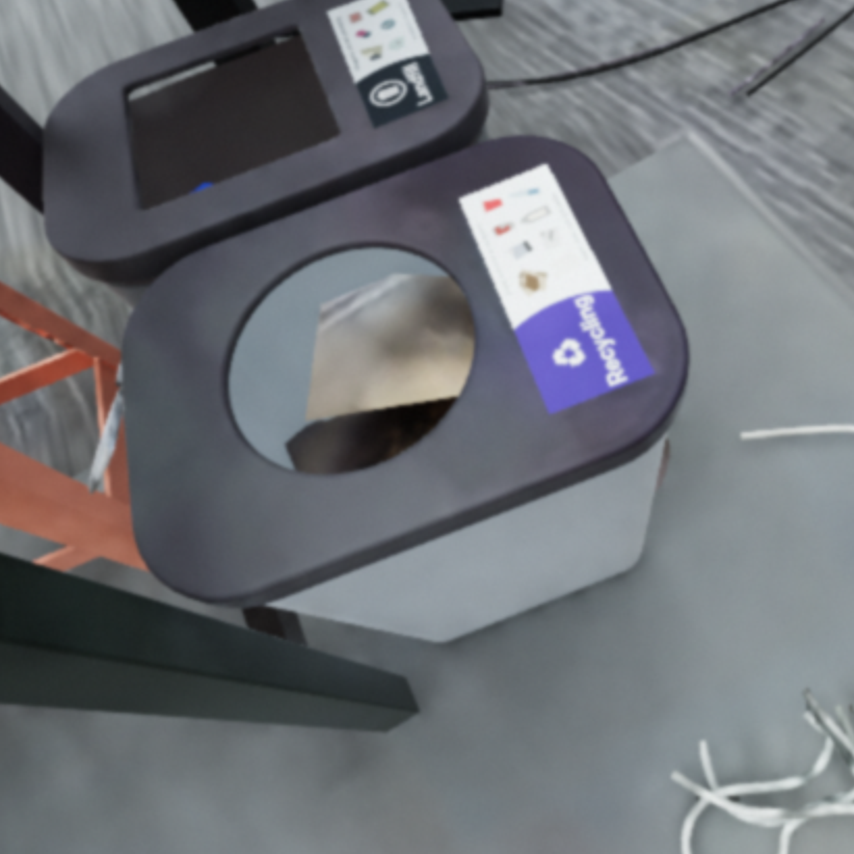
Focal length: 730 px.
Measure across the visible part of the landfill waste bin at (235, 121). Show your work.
Physical span: about 41.0 cm
Edges: (43, 222), (457, 27)
Apparent span = sqrt((457 - 43)^2 + (222 - 27)^2) = 458 px
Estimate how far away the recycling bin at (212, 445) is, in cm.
49.7
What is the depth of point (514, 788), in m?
0.864
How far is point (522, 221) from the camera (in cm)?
56.2
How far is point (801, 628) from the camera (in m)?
0.892
